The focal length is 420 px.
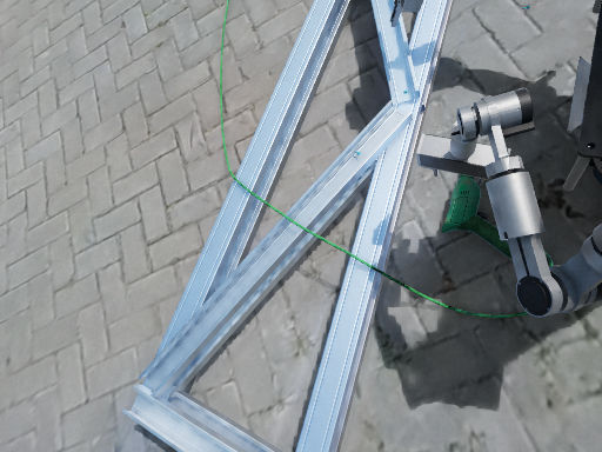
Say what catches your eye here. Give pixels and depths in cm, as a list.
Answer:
- green power drill (465,220): 105.0 cm

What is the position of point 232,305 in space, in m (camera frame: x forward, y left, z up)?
(1.088, 0.178, -0.206)

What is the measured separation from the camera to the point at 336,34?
4.623ft

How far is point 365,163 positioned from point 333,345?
0.47 metres

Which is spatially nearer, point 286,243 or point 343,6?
point 286,243

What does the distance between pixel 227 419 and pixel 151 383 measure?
9.20 inches

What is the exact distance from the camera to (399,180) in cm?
107.9

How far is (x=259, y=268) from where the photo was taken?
3.708ft

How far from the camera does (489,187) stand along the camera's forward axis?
0.63 m

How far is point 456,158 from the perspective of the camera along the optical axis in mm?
774

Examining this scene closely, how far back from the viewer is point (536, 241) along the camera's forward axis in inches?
23.44

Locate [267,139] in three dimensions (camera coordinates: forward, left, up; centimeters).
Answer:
(126.0, 10.1, 26.0)

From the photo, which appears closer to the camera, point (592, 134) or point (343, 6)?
point (592, 134)

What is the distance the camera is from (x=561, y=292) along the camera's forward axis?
0.58 meters

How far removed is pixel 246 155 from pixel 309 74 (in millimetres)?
365

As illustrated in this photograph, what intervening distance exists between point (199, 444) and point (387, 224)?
2.359ft

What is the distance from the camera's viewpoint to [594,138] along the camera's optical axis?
741mm

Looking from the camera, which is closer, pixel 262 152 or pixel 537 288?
pixel 537 288
